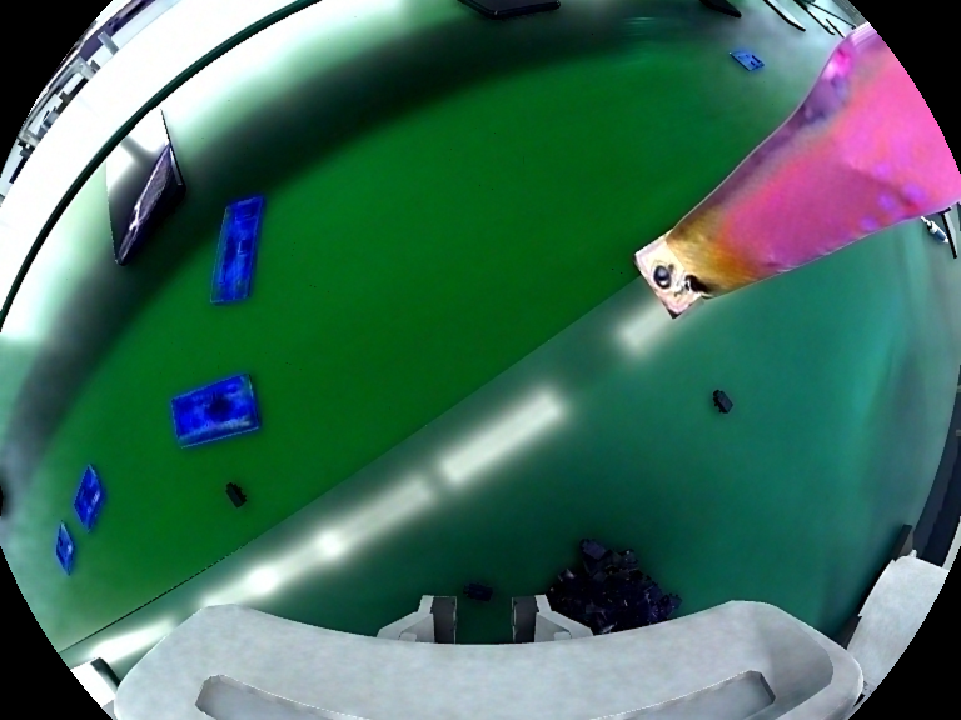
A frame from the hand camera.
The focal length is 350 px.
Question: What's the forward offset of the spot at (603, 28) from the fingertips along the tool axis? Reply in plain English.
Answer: 20 millimetres.

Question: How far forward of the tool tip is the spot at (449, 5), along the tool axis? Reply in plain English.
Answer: About 15 millimetres, forward only.

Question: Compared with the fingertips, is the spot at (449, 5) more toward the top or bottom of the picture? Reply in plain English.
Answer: The spot at (449, 5) is nearer the top of the picture than the fingertips.

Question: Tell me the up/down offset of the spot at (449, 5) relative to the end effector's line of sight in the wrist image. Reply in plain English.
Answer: Target offset 433 millimetres up.

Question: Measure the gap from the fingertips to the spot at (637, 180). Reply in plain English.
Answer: approx 243 millimetres

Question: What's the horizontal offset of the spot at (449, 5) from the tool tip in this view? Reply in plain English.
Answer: 29 millimetres left or so.

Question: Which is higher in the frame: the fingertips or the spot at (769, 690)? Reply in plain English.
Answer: The fingertips are higher in the frame.

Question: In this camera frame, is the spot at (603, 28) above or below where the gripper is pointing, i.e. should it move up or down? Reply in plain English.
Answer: Go up.

